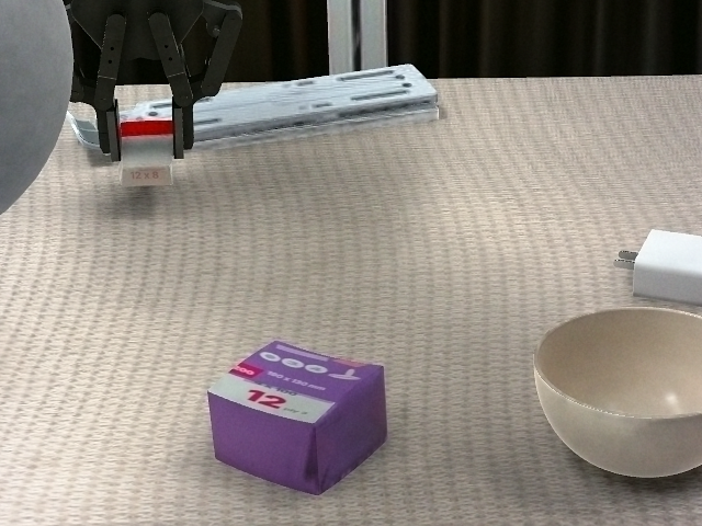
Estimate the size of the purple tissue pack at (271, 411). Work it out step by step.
Real size ≈ 9.9 cm
Edge pixels: (207, 396), (387, 439)
Size in pixels = √((387 − 207)² + (439 − 396)²) = 185 px
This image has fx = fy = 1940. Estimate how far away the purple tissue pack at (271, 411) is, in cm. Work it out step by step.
Distance from the camera = focal length × real size ÷ size in pixels = 1940 × 9.9 ÷ 185 = 103.8 cm
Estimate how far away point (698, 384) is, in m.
1.030
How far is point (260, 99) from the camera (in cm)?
141.3
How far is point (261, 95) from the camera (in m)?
1.418
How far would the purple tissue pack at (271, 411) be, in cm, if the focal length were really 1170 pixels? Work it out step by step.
Distance from the camera = focal length × real size ÷ size in pixels = 1170 × 9.9 ÷ 185 = 62.6 cm
